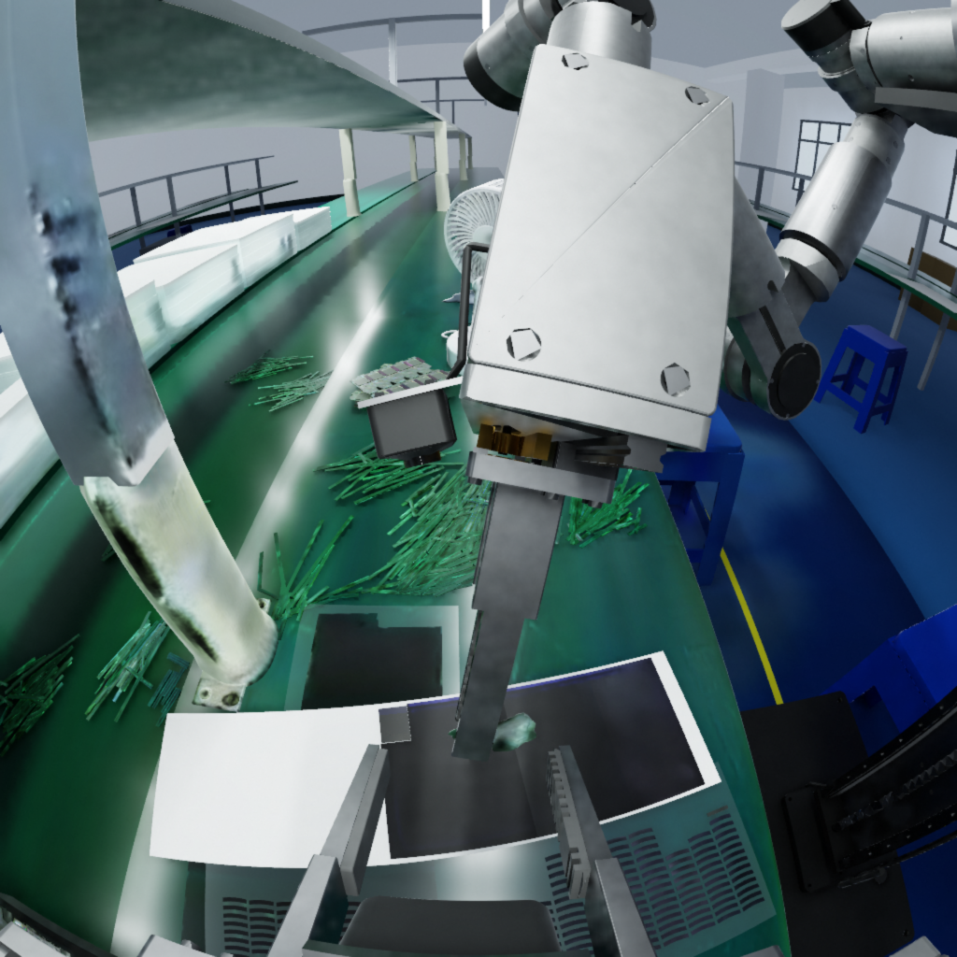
> What's the horizontal offset of the dark sheet seen at x=401, y=665 from the tool tip in this view?
Left 51 mm
> how much to nudge the hand left or right for point x=707, y=625
Right 183 mm
> What's the distance between the gripper's fingertips and point x=419, y=414?
111 mm
> Measured only along the gripper's pointing direction, how far away from the fingertips is the dark sheet seen at x=401, y=665?
182 mm
> Check whether point x=393, y=602 sits less than 600 mm away from the jaw tips.
Yes
> Is point x=707, y=625 beyond where the jaws end up after a 300 mm advance along their pointing direction?
No
